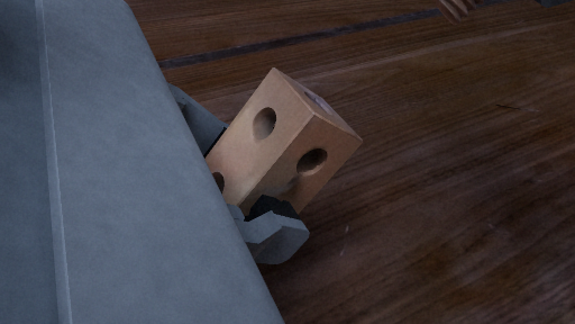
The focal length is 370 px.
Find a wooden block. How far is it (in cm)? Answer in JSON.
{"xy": [302, 135], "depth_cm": 11.6}
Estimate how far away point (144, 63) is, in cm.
12.0
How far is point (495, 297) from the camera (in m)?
0.21
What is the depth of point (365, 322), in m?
0.19
